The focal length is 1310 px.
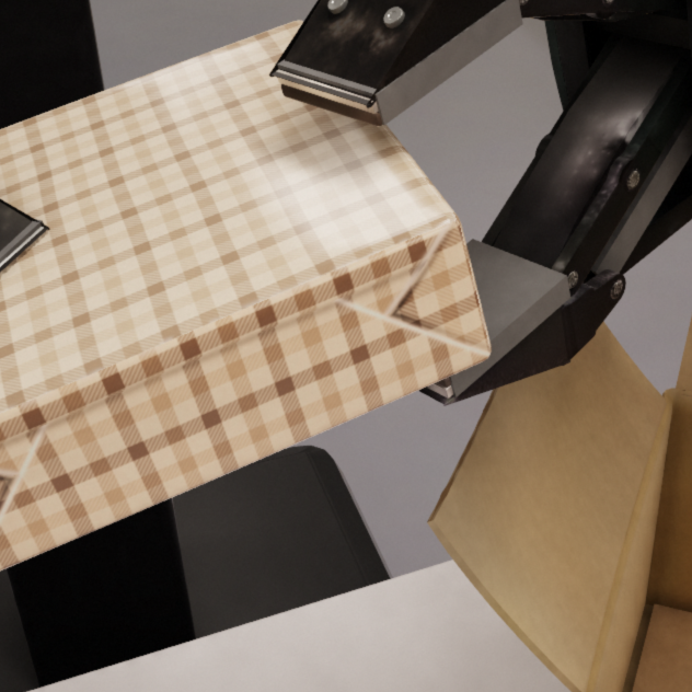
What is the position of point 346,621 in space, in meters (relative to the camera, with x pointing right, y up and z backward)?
(0.000, -0.105, -0.498)

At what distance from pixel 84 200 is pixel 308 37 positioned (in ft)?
0.172

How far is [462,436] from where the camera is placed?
186.6 centimetres

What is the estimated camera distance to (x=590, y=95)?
0.954 ft

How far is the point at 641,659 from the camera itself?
46.5 centimetres

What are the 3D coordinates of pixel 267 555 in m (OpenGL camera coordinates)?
(-0.080, -0.214, -1.331)

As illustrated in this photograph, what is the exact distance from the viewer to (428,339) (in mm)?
224

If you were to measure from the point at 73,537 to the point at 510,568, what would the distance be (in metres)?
0.145

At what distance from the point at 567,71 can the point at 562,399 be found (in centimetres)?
11.0

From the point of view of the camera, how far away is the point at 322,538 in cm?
134.8

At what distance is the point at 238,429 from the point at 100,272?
37 mm

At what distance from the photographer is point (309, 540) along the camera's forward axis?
4.417ft

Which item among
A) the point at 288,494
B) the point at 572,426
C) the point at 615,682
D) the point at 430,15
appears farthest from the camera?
the point at 288,494

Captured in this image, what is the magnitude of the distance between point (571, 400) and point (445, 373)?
0.539ft

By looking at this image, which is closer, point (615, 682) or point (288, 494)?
point (615, 682)

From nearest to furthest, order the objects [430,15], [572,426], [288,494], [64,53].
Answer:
[430,15] → [572,426] → [64,53] → [288,494]

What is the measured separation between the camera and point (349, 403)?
22.6 cm

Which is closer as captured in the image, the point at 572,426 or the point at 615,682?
the point at 572,426

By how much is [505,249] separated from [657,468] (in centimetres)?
16.3

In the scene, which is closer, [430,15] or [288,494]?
[430,15]

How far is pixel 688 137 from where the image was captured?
0.296 meters

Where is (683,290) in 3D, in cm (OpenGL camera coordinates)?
(55.2, 9.0, -215.3)

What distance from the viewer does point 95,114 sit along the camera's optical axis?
0.277 m
